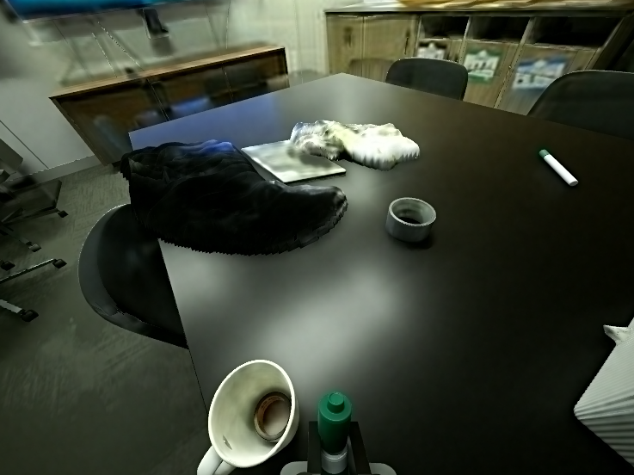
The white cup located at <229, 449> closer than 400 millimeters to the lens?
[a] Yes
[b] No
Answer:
[a] Yes
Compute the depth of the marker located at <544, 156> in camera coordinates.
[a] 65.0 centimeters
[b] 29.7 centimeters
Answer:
[a] 65.0 centimeters
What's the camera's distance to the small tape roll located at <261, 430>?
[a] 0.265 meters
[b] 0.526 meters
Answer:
[a] 0.265 meters
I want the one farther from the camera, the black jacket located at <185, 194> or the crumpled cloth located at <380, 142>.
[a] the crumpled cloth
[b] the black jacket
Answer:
[a] the crumpled cloth
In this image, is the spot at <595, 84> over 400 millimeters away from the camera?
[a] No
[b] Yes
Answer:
[b] Yes
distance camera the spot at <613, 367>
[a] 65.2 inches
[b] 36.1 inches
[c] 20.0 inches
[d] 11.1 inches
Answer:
[d] 11.1 inches
